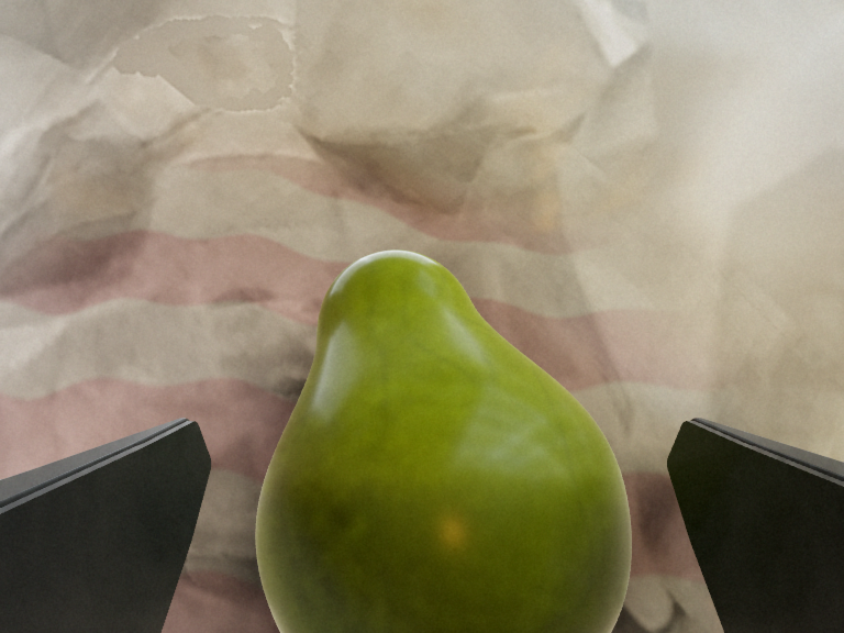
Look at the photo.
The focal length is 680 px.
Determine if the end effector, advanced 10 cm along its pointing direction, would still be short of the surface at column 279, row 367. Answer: Nope.
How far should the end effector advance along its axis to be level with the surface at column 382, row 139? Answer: 9.5 cm.
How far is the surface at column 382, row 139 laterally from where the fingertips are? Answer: 1.3 cm left.
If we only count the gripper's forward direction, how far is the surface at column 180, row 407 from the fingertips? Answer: 3.5 cm.
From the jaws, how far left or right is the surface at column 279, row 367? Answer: 3.7 cm left.
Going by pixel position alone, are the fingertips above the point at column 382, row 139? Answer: Nope.
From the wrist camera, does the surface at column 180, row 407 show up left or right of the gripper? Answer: Left.
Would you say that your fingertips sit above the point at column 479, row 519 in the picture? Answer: Yep.
